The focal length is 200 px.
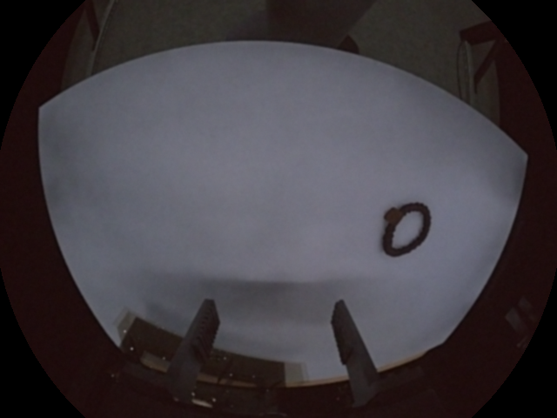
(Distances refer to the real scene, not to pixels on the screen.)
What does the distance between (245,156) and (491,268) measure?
1.646 feet

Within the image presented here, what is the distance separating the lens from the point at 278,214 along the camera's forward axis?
0.156m

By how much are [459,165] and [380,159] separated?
0.374ft

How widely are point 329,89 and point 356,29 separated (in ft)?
2.708

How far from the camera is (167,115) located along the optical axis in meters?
0.124

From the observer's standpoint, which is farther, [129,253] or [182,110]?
[129,253]

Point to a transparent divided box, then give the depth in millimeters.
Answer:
(256, 383), 192 millimeters

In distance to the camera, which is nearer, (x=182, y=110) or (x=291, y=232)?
(x=182, y=110)

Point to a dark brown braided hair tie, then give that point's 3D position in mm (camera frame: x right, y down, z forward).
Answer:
(395, 215), at (104, 6, 153)

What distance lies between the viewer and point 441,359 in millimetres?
708

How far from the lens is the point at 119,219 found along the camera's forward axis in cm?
15.2

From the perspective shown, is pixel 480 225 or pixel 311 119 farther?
pixel 480 225

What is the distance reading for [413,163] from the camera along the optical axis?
14.4cm

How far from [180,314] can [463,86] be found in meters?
1.459

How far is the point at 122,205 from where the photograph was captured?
14.7 centimetres

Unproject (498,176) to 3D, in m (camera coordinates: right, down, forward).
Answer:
(0.317, -0.047, 0.150)

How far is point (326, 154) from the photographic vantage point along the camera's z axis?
0.141 meters

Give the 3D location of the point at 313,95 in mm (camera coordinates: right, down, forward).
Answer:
(26, -83, 125)

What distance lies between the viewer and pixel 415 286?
0.200 metres
